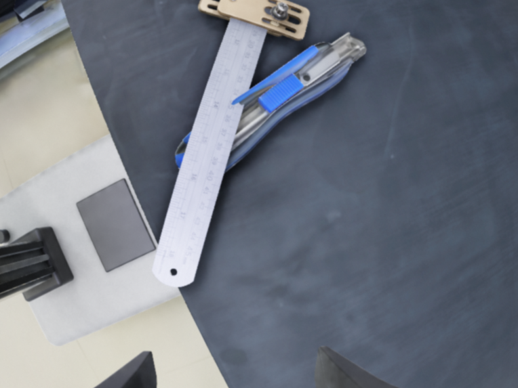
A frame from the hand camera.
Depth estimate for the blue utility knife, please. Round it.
9 inches
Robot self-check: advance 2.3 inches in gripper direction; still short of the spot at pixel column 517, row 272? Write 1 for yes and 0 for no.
1
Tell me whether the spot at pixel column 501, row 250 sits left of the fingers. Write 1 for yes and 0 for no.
0
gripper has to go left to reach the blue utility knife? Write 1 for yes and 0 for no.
0
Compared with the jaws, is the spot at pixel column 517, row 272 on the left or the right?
right
